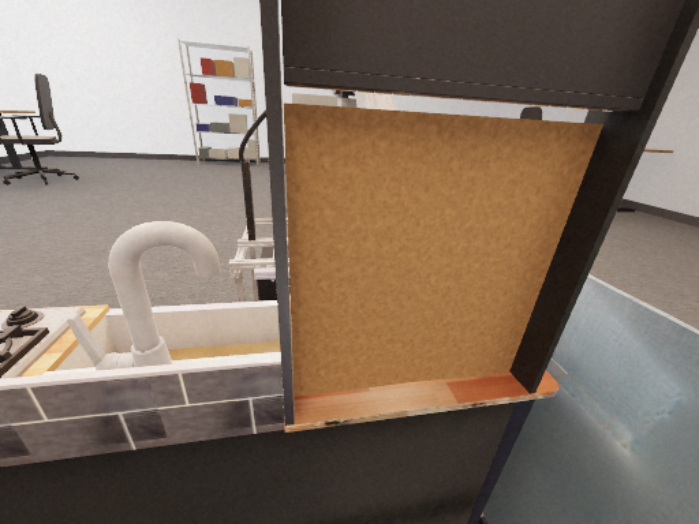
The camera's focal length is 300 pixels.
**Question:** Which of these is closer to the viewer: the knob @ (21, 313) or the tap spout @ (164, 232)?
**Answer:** The tap spout

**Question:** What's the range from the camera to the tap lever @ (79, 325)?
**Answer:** Approximately 0.33 m

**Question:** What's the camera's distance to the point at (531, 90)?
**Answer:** Approximately 0.25 m

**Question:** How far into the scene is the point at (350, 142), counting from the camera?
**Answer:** Approximately 0.27 m

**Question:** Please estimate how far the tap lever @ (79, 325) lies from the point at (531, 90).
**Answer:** Approximately 0.51 m

